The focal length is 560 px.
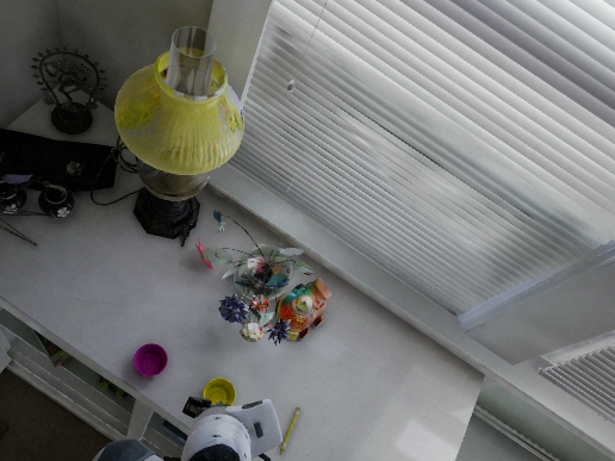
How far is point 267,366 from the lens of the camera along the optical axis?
109.9 cm

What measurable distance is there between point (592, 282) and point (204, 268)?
71.0 centimetres

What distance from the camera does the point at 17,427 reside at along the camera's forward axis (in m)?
1.84

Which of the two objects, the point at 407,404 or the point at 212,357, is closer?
the point at 212,357

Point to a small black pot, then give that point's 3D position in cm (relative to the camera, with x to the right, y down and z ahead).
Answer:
[48,203], at (-49.8, -5.3, 104.8)

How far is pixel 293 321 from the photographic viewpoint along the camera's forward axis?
1.11 meters

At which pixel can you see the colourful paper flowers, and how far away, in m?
[269, 266], 1.120 m

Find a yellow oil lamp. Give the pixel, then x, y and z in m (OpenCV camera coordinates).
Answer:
(174,219), at (-0.275, -0.022, 1.139)

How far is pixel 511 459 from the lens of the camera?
4.623ft

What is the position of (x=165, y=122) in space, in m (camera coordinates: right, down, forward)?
(-0.207, -0.158, 0.798)

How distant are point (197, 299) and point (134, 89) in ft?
1.50

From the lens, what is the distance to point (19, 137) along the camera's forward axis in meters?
1.13

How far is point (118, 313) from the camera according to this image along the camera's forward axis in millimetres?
1052

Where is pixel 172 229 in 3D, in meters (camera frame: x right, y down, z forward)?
(-0.281, -0.003, 1.144)

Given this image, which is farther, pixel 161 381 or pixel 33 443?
pixel 33 443

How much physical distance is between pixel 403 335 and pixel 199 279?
0.46 m

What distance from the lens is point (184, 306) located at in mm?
1098

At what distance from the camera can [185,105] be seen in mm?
792

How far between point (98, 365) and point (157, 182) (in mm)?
350

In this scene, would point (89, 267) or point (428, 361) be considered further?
point (428, 361)

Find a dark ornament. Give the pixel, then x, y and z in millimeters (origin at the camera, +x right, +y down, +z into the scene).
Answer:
(82,120), at (-490, -239, 1191)
